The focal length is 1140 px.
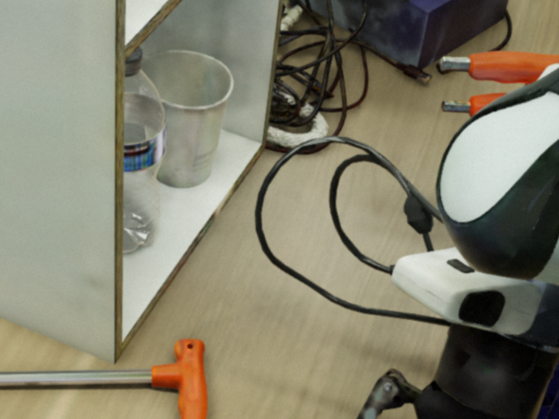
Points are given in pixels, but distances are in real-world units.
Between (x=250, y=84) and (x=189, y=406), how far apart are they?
13.52 inches

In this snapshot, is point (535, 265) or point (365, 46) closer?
point (535, 265)

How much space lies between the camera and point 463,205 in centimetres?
61.3

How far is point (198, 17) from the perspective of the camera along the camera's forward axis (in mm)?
1073

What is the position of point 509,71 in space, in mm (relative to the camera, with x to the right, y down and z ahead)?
(180, -108, 894)

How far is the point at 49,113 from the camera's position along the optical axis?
788mm

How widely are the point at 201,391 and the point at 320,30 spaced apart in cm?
50.6

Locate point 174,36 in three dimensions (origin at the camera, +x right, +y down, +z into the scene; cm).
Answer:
(-10.1, -16.6, 110.0)

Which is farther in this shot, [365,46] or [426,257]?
[365,46]

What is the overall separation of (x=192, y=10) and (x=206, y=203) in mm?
180

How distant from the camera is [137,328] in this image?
96.9 centimetres

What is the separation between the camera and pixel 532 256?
601 millimetres

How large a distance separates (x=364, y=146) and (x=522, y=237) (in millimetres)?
209

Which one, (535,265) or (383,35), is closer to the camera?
(535,265)

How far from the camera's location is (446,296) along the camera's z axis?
2.288 feet

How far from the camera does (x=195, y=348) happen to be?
938 mm

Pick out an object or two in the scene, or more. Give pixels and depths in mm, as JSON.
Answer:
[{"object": "large orange hex key", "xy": [193, 383], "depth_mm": 913}]

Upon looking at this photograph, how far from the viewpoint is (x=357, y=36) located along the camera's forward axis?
1304 millimetres
